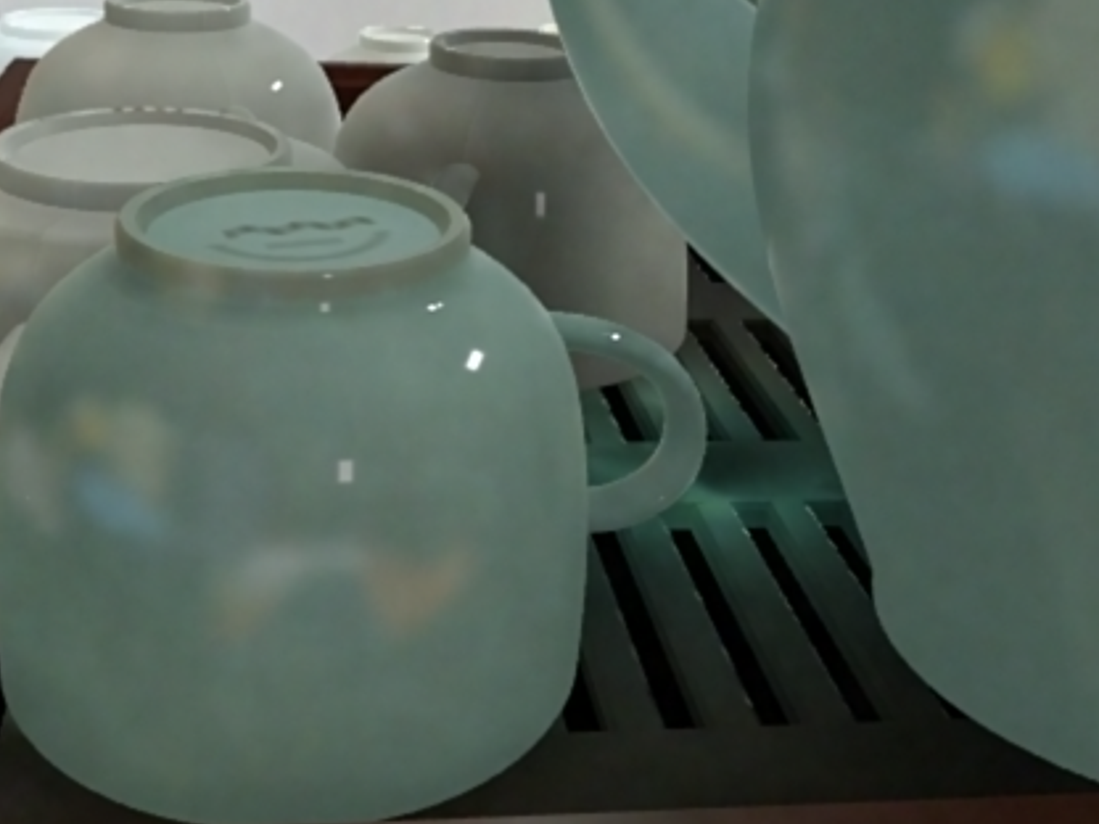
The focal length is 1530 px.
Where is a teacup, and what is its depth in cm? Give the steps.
Location: (223, 405)
Edges: (127, 805), (467, 214)
Size in the image = √((467 - 127)² + (805 - 214)²) = 682 px
Real size ≈ 6.4 cm
Distance = focal length · real size / size in the image = 1530 · 6.4 / 682 = 14.4 cm
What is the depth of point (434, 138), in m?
0.230
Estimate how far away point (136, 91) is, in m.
0.253
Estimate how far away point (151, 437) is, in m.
0.132
